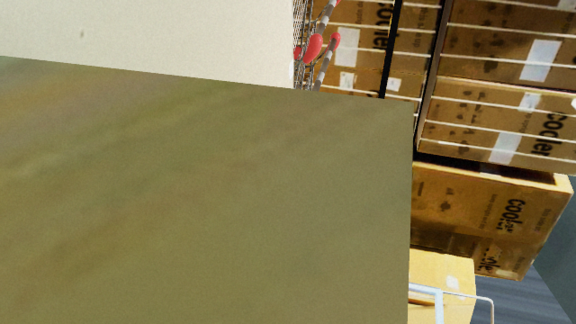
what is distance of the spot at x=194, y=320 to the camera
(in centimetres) Close to 11.2 cm.
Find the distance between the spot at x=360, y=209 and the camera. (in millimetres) Estimated at 138 mm.
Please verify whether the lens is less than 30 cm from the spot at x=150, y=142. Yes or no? Yes
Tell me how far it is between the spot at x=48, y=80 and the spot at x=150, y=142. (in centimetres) Around 7.4 cm.
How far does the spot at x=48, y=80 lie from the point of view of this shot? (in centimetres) Around 19.7 cm.
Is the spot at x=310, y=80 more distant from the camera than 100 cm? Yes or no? Yes
